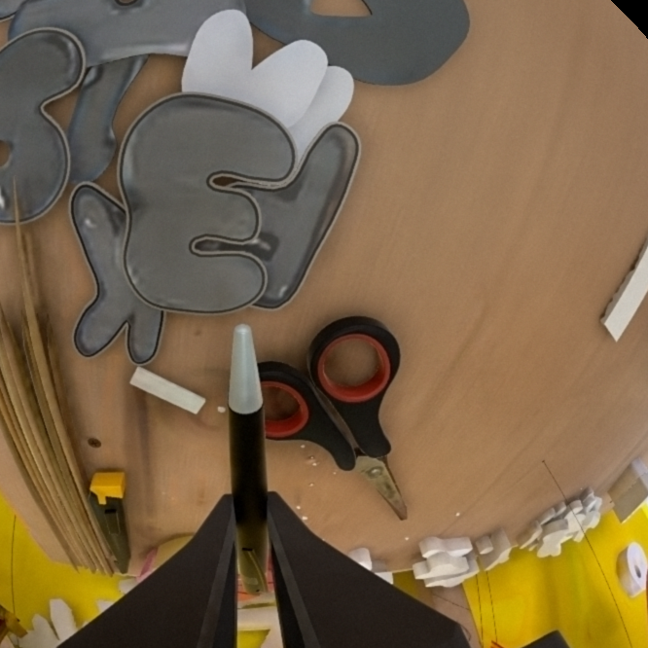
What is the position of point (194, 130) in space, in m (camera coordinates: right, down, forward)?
(-0.031, -0.052, 0.081)

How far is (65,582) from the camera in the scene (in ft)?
0.698

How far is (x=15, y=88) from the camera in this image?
0.058m

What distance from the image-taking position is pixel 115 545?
0.161 m

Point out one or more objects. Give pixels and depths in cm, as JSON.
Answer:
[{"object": "wooden skewer", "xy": [48, 388], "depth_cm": 10.3}, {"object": "black pen", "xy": [256, 536], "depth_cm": 9.9}, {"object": "grey letter stencil", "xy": [282, 235], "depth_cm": 10.4}]

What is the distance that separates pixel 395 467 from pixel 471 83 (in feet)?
0.584

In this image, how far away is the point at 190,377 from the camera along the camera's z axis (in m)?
0.124

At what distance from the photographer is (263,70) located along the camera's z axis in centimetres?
7.8

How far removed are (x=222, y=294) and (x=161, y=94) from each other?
2.51 inches

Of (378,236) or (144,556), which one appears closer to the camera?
(378,236)

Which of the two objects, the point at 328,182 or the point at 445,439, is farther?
the point at 445,439

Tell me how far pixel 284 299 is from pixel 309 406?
0.043m

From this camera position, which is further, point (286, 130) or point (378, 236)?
point (378, 236)

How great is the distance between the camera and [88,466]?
0.450 ft

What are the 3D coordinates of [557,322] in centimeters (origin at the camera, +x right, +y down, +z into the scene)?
(11.5, -0.5, 15.2)

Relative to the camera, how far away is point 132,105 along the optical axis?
76 mm

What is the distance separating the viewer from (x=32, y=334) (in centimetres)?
9.1

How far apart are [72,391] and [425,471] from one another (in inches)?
7.38
